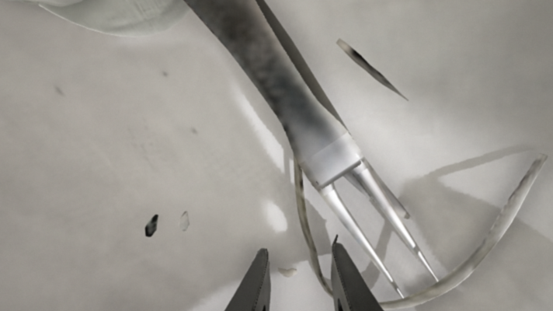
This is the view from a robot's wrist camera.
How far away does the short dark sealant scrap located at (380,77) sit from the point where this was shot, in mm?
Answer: 74 millimeters
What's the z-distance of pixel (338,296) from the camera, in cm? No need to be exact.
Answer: 8 centimeters
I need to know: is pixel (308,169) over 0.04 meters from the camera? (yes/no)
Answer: yes
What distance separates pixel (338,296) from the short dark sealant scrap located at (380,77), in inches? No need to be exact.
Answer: 3 inches
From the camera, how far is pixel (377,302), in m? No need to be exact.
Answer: 0.06 meters
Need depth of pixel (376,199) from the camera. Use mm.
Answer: 79 millimeters
